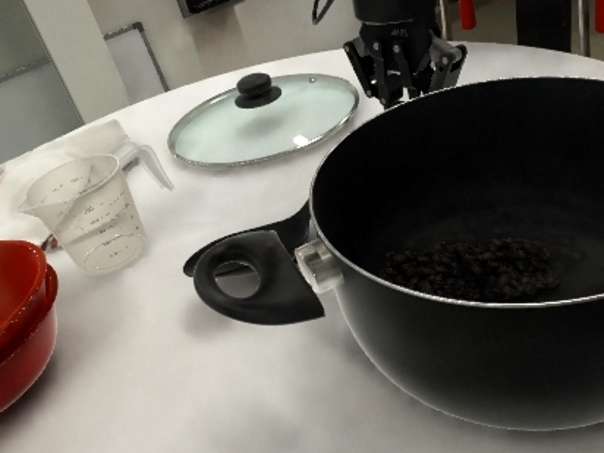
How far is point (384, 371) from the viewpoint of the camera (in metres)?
0.337

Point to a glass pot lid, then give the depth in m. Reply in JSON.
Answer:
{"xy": [271, 118], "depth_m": 0.673}

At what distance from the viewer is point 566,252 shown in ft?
1.331

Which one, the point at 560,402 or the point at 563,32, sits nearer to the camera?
the point at 560,402

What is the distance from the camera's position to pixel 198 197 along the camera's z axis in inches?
24.34

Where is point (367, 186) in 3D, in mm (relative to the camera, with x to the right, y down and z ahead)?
(50, -30, 439)

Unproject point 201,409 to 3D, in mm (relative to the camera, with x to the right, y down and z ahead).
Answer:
(-64, 118, 383)

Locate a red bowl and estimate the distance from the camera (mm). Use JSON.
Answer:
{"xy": [27, 365], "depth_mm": 414}

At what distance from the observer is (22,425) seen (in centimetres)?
41.4

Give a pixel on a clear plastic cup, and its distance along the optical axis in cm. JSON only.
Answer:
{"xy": [96, 213], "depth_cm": 49.9}

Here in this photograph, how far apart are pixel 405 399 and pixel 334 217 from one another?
0.427ft

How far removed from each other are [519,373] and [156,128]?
0.656m

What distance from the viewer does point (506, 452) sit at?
30.3 cm

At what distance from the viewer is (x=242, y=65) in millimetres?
2371

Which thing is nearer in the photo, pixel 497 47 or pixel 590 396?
pixel 590 396

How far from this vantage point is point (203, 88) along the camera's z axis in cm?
90.1

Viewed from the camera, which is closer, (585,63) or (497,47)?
(585,63)

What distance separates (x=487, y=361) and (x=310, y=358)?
15.2cm

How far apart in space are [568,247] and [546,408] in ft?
0.554

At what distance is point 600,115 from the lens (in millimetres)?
400
